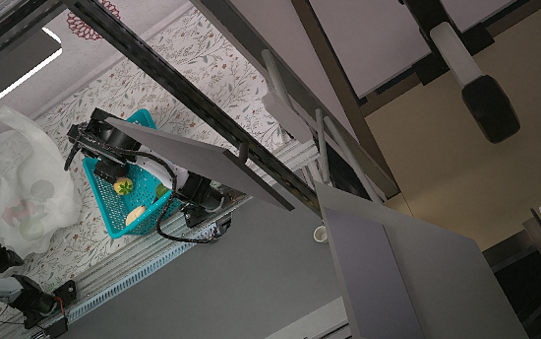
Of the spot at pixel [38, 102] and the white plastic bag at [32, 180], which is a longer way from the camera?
spot at pixel [38, 102]

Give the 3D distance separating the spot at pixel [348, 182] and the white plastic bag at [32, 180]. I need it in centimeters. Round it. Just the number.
95

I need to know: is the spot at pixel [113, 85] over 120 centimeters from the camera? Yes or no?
Yes

